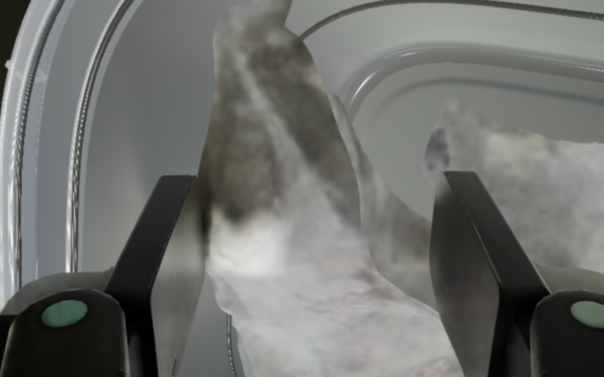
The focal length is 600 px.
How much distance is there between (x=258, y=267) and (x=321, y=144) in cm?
2.7

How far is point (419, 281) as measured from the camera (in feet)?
0.403

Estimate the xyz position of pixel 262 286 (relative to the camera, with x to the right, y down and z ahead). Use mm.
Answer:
(-8, 19, 118)

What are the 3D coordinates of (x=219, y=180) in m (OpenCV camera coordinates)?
(-0.015, -0.001, 0.112)

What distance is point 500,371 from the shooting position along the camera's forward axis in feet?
0.258

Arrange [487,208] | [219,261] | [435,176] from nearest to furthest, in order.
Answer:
1. [487,208]
2. [219,261]
3. [435,176]

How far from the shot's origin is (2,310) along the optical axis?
74 mm

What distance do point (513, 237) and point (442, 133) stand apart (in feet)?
0.223

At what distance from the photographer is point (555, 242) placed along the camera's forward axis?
0.138 metres

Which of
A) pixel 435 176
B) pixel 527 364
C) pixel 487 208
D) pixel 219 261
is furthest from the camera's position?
pixel 435 176

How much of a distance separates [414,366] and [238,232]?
0.059 metres

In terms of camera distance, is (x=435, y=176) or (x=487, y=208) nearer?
(x=487, y=208)

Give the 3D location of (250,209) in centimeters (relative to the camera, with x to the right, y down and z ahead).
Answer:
(-0.9, 0.4, 10.7)

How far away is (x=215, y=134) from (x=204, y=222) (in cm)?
1.7

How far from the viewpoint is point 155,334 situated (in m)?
0.076

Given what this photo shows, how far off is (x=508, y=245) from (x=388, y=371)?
66mm

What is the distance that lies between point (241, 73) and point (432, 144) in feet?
0.217

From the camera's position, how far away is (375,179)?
116mm

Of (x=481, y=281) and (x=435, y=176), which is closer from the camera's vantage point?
(x=481, y=281)

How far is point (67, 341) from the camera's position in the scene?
61 mm

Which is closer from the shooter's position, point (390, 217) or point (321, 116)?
point (321, 116)

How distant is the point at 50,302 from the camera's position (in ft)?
0.221

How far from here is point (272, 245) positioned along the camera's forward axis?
10.7 centimetres
